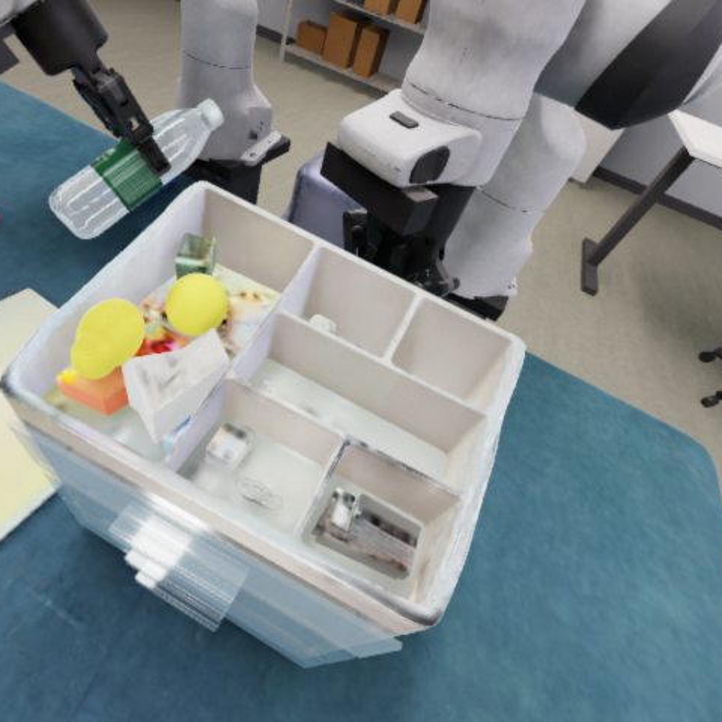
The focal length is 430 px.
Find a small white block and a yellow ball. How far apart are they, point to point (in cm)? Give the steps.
Small white block: pixel (220, 447), depth ≈ 19.9 cm
Yellow ball: pixel (196, 313), depth ≈ 21.3 cm
Gap in the image plane ≈ 6.6 cm
Depth gap = 21.3 - 19.9 = 1.4 cm
Straight-line distance = √(gap in the image plane² + depth gap²) = √(6.6² + 1.4²) = 6.7 cm
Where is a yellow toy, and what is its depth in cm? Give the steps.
Pixel: (91, 351)
Edges: (75, 369), (136, 307)
Apparent size = √((136 - 75)² + (369 - 307)²) = 87 px
True size ≈ 3.9 cm
Depth = focal length · true size / apparent size = 430 · 3.9 / 87 = 19.3 cm
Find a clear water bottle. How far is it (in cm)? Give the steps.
Pixel: (98, 200)
Edges: (63, 222), (204, 115)
Apparent size = √((204 - 63)² + (222 - 115)²) = 177 px
True size ≈ 20.4 cm
Depth = focal length · true size / apparent size = 430 · 20.4 / 177 = 49.6 cm
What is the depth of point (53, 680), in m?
0.281
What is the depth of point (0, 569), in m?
0.313
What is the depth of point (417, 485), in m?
0.192
